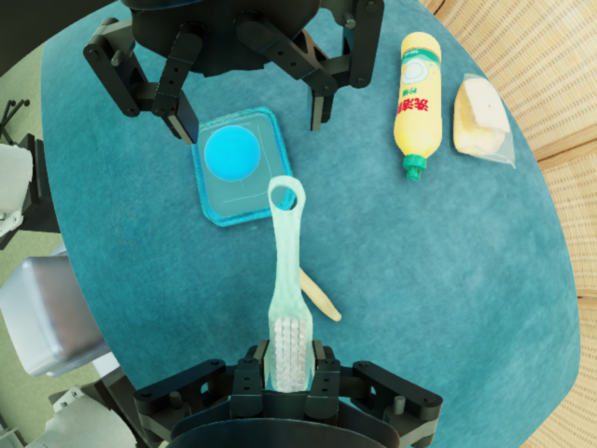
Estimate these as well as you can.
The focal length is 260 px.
[request] Report the depth value at the yellow bottle at [425, 49]. Roughly is fine.
[reply] 26 centimetres
[request] Q: in the gripper's frame, how should the end effector translate to align with the yellow bottle at [425, 49]? Roughly is fine.
[reply] right 17 centimetres, up 33 centimetres
[request] Operator check: the blue ball at [240, 144] left or right of TCP?
[reply] left
[request] Along the line the hand is pointing, how far ahead of the fingertips does the blue ball at [240, 144] lie? Roughly is fine.
[reply] 6 centimetres
